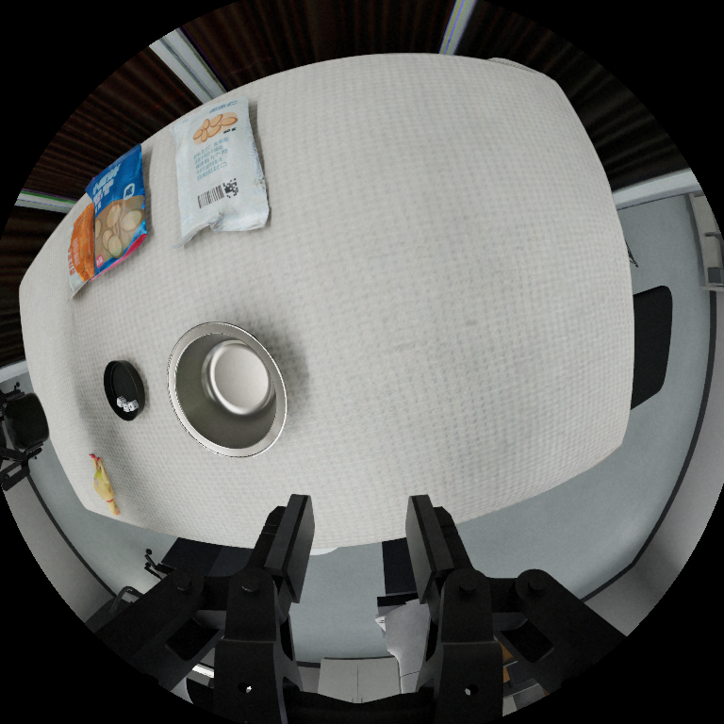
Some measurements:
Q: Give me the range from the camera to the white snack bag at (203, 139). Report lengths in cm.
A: 17.0 centimetres.
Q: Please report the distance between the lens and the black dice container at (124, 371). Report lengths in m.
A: 0.247 metres.
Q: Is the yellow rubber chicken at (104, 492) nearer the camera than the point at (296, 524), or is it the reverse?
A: The point at (296, 524).
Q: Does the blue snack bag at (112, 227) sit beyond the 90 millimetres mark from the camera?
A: Yes.
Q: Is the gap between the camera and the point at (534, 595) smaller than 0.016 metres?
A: No.
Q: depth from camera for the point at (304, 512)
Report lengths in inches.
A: 3.1 inches.
